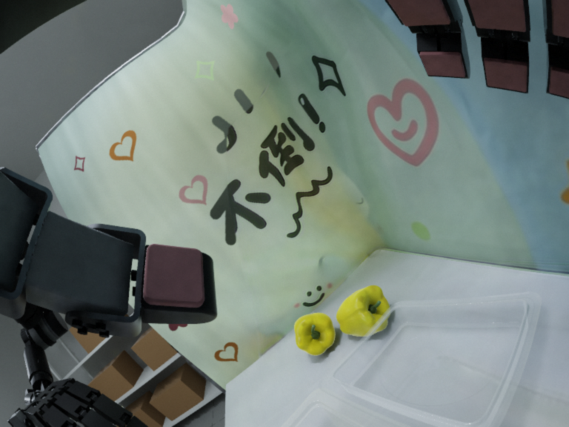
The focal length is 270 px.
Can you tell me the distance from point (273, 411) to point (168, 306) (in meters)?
0.404

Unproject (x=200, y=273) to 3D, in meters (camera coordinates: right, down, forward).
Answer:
(-0.029, 0.021, 0.086)

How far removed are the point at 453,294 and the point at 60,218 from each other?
1.356 feet

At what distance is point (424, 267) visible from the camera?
1.380 feet

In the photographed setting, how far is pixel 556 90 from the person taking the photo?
0.070m

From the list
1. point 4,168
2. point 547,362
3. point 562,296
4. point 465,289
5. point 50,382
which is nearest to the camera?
point 4,168

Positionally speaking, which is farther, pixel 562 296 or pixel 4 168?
pixel 562 296

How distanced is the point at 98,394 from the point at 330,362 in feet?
1.228

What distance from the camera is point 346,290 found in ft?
1.866

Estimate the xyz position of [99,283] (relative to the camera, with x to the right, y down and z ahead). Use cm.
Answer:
(-5.9, 2.2, 6.8)

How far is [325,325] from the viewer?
1.364 ft

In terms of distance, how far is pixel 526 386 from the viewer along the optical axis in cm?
13.0

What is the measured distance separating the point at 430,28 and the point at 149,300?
0.557 feet

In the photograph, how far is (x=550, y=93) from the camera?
0.074 metres

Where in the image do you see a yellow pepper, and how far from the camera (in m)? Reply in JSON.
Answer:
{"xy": [358, 306], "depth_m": 0.359}

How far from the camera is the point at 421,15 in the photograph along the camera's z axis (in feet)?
0.279

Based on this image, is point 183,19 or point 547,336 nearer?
point 547,336

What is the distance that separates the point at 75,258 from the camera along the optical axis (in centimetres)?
6.6
